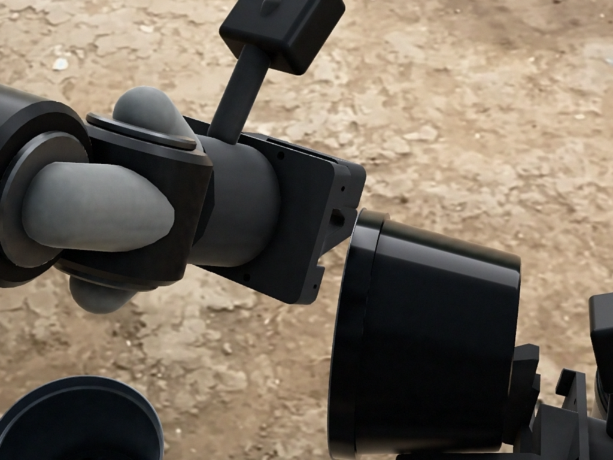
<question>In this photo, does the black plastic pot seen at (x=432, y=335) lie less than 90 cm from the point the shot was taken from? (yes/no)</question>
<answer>yes</answer>
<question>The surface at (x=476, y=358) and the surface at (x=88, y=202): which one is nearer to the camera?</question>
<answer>surface at (x=88, y=202)</answer>
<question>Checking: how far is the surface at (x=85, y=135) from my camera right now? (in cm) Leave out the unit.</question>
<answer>38.0</answer>
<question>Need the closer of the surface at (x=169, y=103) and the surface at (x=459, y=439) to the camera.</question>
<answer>surface at (x=169, y=103)</answer>
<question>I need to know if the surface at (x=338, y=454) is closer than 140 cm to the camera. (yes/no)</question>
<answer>yes</answer>
